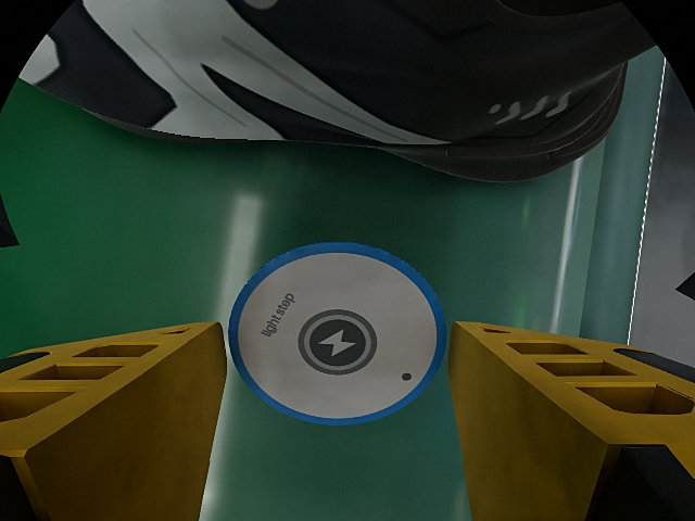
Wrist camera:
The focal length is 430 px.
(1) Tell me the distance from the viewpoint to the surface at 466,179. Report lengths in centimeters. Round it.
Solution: Around 17 centimeters
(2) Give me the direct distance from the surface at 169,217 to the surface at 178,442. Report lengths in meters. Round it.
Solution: Around 0.10 meters
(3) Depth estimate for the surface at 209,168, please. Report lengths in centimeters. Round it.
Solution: Around 16 centimeters
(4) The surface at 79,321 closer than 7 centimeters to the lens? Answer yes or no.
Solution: No
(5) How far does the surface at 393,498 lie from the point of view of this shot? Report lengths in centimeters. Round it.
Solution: Around 16 centimeters
